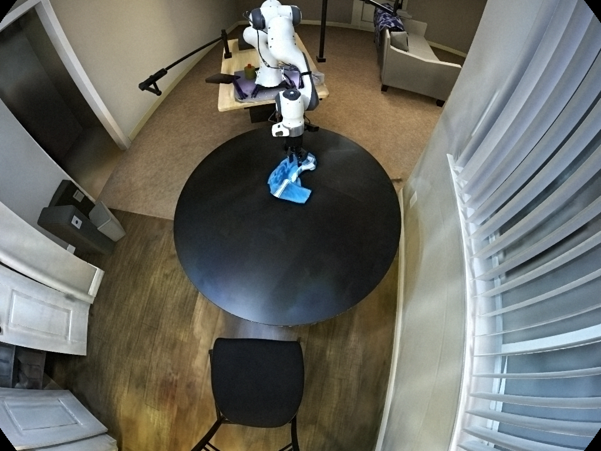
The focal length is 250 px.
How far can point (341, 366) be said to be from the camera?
144.2cm

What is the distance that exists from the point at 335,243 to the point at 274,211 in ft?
0.985

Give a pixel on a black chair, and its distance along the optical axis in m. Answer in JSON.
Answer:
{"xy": [260, 378], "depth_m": 1.006}

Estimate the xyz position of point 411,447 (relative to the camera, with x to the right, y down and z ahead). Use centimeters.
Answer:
(53.9, 107.9, 78.8)

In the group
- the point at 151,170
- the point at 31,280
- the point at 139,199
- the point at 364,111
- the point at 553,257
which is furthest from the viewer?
the point at 364,111

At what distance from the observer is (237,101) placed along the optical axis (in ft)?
4.395

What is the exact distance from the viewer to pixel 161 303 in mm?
1619

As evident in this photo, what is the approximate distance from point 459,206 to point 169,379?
2.046 meters

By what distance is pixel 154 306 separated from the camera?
1.606 metres

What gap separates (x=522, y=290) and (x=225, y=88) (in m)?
1.880

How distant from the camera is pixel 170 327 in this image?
60.67 inches

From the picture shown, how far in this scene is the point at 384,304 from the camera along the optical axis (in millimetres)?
1626

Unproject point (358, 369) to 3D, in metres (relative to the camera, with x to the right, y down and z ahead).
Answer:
(0.381, 0.949, 1.427)

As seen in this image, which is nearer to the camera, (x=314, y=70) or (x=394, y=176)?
(x=314, y=70)

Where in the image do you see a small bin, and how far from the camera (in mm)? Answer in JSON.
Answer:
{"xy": [103, 215], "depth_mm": 1625}

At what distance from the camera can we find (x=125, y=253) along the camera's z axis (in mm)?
1794

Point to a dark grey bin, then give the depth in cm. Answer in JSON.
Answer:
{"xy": [60, 226], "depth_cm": 125.0}

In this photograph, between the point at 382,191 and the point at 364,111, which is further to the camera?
the point at 364,111

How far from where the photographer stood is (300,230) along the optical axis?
1045mm

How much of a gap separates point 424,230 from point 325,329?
90.0 centimetres
